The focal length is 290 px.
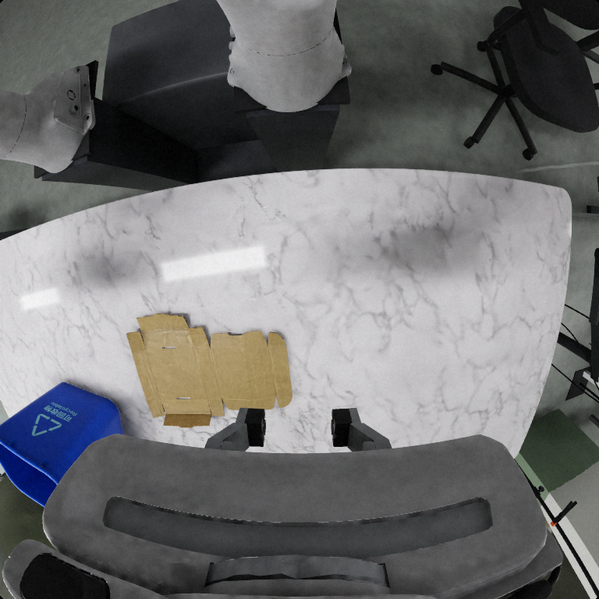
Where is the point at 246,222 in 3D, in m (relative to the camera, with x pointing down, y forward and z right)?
(-0.113, 0.414, -0.079)

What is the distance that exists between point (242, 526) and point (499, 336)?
55.0cm

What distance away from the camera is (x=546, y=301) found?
0.435 meters

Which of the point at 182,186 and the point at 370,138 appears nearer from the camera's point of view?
the point at 182,186

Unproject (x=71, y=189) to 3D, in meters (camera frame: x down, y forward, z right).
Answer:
(-0.560, 1.079, -1.158)

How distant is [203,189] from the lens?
400 millimetres

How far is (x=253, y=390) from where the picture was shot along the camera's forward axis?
0.483m

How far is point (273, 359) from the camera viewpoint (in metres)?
0.469

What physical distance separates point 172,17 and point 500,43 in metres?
0.963

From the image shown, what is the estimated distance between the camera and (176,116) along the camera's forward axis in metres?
0.578

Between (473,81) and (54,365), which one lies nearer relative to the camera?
(54,365)

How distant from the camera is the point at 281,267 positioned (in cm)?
43.1

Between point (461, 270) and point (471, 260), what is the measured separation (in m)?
0.025

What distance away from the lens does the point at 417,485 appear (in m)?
0.090

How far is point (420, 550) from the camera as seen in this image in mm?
62

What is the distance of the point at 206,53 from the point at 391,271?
1.800 ft

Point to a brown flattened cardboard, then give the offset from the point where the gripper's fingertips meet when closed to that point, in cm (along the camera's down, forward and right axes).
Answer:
(170, 370), offset (5.7, 31.6, -23.4)
